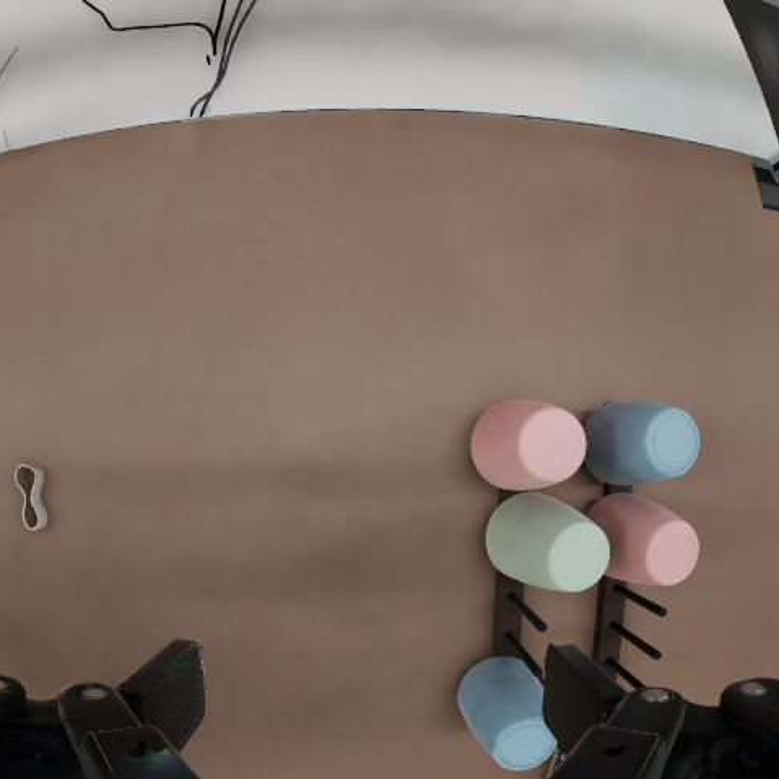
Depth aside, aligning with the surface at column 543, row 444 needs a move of twelve centimetres right and seven centimetres up.
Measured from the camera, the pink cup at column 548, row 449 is thirty-six centimetres away.
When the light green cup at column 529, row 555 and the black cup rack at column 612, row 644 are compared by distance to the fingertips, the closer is the light green cup.
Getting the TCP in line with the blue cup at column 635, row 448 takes twenty centimetres right and seven centimetres up.
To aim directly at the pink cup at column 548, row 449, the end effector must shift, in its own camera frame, up.
